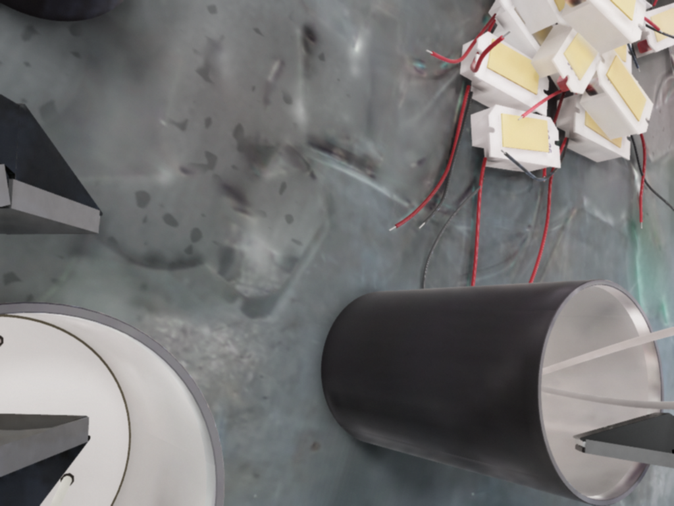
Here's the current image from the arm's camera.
Need to align with the spot at (617, 394): what's my horizontal and vertical correction, in centimetres? Number only. Use signs: + is right and down.
[21.1, 4.0]
How far across, left or right, is the lamp housing at (478, 388) from the jaws, in centimetres? Number only. Positive means right.
12.9
Is the spot at (398, 300) less than 16 cm away from the gripper tips or not? (yes/no)
no
